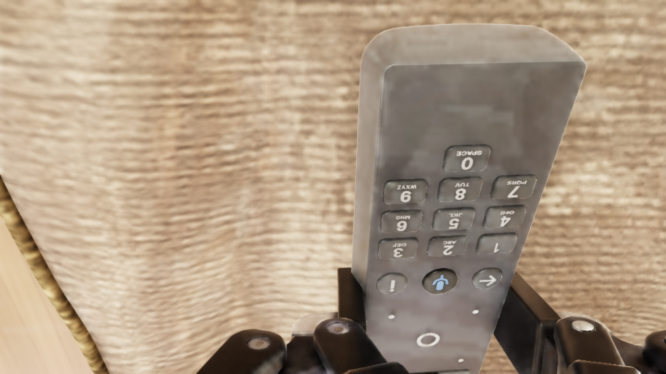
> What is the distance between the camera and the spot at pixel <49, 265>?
18.4 centimetres
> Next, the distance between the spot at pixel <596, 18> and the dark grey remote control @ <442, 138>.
7.6 centimetres
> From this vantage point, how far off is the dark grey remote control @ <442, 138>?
11.2 centimetres
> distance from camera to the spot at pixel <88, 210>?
16.5 centimetres
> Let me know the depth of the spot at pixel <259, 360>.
10.6 centimetres
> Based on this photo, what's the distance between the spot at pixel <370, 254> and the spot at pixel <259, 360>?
4.2 centimetres
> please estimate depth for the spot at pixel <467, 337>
16.1 centimetres
